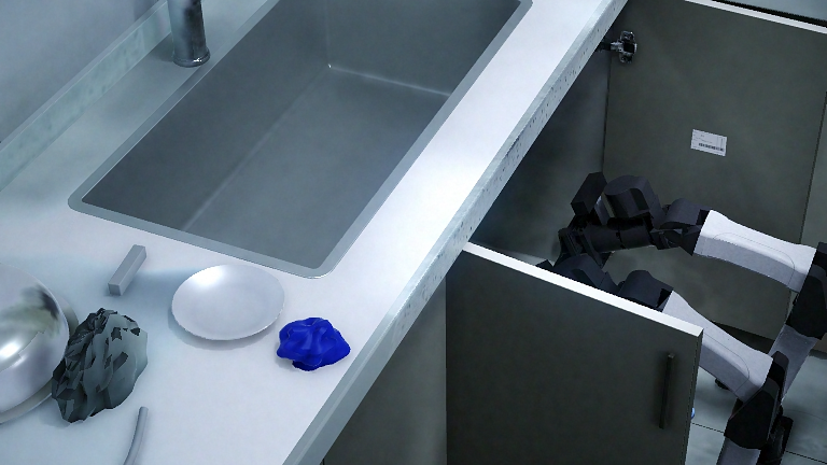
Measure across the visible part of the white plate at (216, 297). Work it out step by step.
Real span ≈ 13.6 cm
Opposite edges: (172, 302), (285, 302)
Span in the image = 285 − 172 = 113 px
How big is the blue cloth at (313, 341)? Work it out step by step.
Real span ≈ 7.8 cm
Opposite edges: (276, 354), (341, 333)
Span in the image = √((341 − 276)² + (354 − 333)²) = 68 px
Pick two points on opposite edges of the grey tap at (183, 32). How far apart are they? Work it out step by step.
Real span ≈ 4.7 cm
Opposite edges: (172, 34), (204, 31)
Span in the image = √((204 − 172)² + (34 − 31)²) = 32 px
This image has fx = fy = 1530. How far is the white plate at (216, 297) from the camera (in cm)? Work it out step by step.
Depth = focal length × real span ÷ span in the image = 1530 × 13.6 ÷ 113 = 184.1 cm
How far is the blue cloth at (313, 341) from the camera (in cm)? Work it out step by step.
Depth = focal length × real span ÷ span in the image = 1530 × 7.8 ÷ 68 = 175.5 cm
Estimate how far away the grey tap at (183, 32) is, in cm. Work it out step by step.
Depth = focal length × real span ÷ span in the image = 1530 × 4.7 ÷ 32 = 224.7 cm
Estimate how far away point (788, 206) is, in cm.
263.0
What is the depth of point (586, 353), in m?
2.00
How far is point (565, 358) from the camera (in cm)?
202.1
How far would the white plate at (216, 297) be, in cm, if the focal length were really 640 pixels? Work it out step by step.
Depth = focal length × real span ÷ span in the image = 640 × 13.6 ÷ 113 = 77.0 cm
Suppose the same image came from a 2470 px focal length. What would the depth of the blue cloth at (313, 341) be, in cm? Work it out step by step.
Depth = focal length × real span ÷ span in the image = 2470 × 7.8 ÷ 68 = 283.3 cm
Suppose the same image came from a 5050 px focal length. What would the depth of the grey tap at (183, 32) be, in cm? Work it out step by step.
Depth = focal length × real span ÷ span in the image = 5050 × 4.7 ÷ 32 = 741.7 cm
